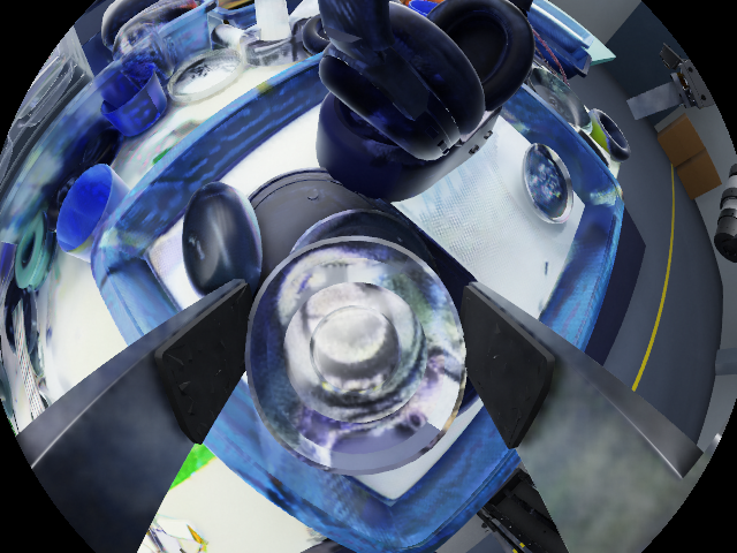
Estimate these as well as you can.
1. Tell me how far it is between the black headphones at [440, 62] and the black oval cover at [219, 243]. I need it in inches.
4.8
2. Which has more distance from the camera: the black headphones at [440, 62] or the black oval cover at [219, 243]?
black oval cover
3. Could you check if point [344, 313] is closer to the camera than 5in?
Yes.
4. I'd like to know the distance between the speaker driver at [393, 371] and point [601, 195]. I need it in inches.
10.2
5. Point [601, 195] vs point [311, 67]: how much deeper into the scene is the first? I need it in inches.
1.4
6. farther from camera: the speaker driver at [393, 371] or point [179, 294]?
point [179, 294]
